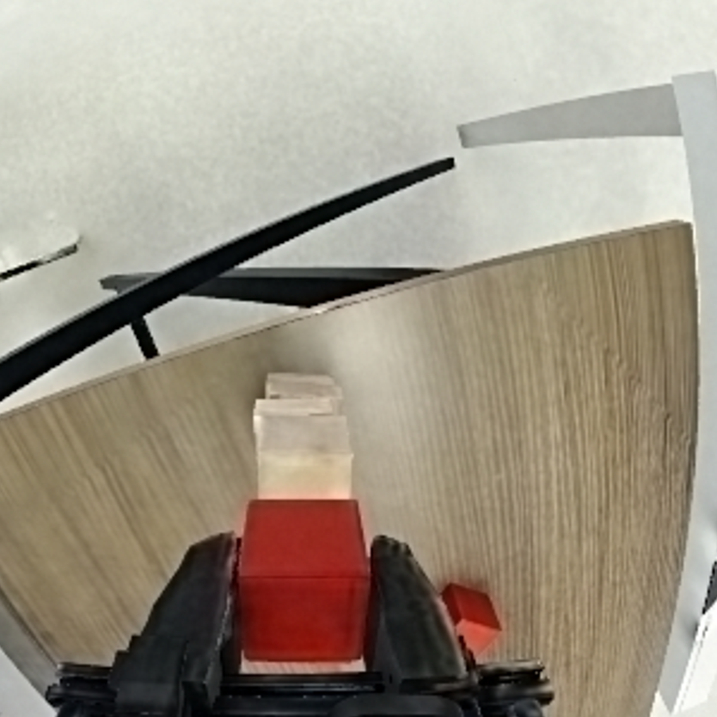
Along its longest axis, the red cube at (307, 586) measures 4.1 cm.
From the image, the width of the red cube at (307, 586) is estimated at 2.9 cm.
